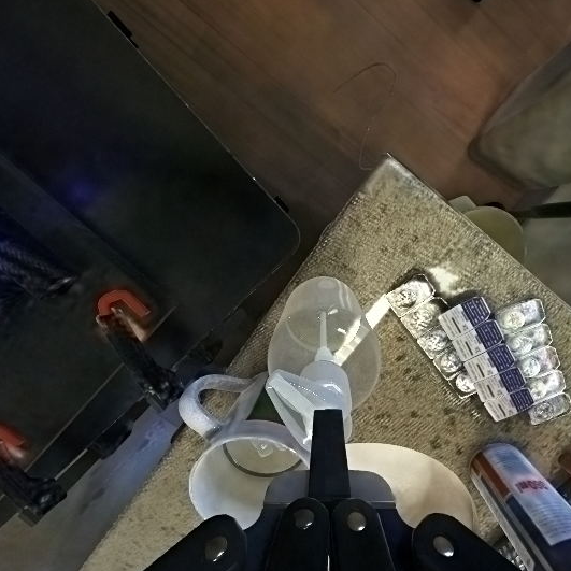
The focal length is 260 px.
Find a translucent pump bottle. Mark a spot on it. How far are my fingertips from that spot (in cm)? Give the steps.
Where the fingertips would meet: at (327, 432), depth ~ 10.8 cm
Translucent pump bottle: at (339, 330), depth ~ 14.5 cm
Ahead = object depth - fingertip depth = 14.5 - 10.8 = 3.7 cm
Right of the fingertips ~ 0.7 cm
Down from the fingertips ~ -3.6 cm
Total distance = sqrt(ahead**2 + right**2 + down**2) = sqrt(3.7**2 + 0.7**2 + (-3.6)**2) = 5.2 cm
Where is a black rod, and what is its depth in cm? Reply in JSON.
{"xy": [552, 210], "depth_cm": 74.9}
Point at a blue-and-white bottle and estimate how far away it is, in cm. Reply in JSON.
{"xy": [543, 534], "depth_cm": 22.0}
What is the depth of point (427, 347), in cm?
27.7
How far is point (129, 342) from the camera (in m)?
0.239
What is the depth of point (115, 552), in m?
0.344
